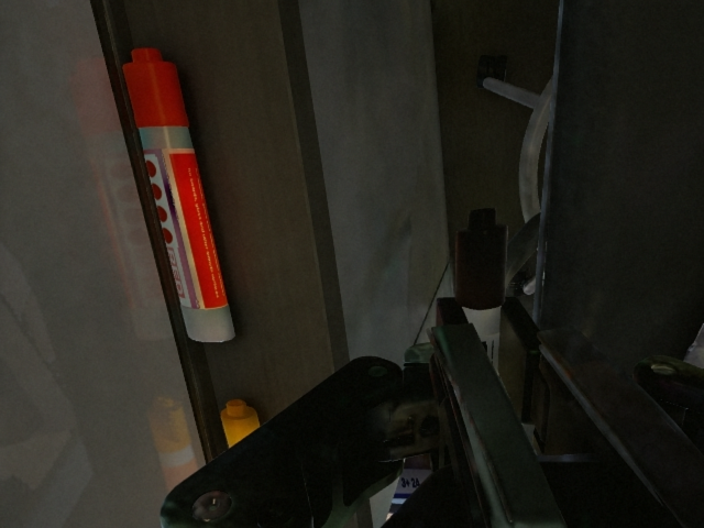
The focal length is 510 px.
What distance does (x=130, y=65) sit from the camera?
0.201m

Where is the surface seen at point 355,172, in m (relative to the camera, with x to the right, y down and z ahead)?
(0.004, -0.092, 0.506)

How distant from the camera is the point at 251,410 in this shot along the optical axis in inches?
9.79

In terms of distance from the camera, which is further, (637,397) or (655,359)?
(655,359)

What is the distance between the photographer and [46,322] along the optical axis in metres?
0.175

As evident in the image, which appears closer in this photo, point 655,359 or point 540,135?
point 655,359

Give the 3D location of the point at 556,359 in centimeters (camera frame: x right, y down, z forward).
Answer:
(4.2, 2.0, 10.5)

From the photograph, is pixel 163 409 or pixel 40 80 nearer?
pixel 40 80

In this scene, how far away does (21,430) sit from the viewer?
165 mm

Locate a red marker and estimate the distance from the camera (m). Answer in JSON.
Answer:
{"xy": [204, 316], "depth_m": 0.229}

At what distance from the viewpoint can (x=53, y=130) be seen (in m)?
0.180

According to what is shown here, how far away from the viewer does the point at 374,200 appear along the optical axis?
0.566 meters

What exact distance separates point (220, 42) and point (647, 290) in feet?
0.921

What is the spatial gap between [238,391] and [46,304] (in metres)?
0.108

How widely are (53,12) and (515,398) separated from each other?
7.94 inches

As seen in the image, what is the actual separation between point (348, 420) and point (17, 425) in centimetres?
12.5

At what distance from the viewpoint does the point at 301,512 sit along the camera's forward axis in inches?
3.04

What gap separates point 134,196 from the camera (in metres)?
0.216
